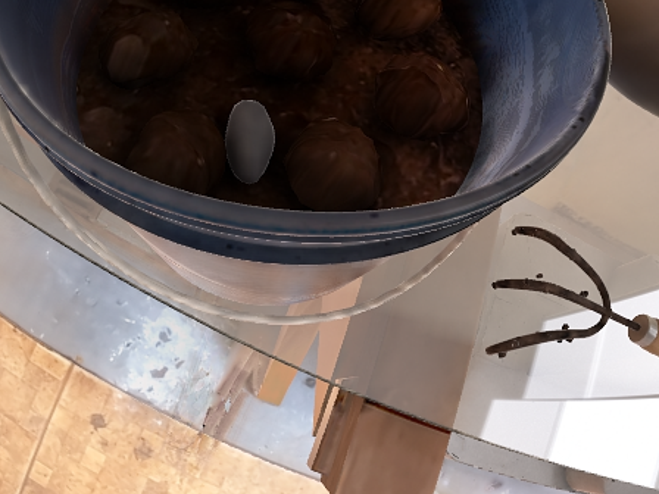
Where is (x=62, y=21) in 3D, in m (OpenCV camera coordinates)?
(-0.087, -0.069, 0.124)

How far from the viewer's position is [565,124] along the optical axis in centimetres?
9.3

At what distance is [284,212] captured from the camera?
0.236 ft

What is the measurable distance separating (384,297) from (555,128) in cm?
9.6

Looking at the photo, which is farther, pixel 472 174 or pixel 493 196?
pixel 472 174

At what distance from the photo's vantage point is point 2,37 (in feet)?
0.257

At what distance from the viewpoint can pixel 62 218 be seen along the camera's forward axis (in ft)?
0.376

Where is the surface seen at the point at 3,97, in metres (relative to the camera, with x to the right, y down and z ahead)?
(-0.059, -0.025, 0.069)

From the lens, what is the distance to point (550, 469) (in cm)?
75.9

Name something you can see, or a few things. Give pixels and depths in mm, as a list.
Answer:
- small stone [255,138]: 135 mm

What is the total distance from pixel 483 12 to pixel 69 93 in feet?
0.494

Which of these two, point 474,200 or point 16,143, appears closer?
point 474,200

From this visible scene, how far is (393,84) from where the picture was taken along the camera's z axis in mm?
142

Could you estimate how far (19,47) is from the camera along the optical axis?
9.2 centimetres

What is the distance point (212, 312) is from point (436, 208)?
3.56 inches

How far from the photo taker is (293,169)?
0.432 feet

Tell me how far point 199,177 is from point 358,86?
0.068m

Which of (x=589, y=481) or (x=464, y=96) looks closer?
(x=464, y=96)
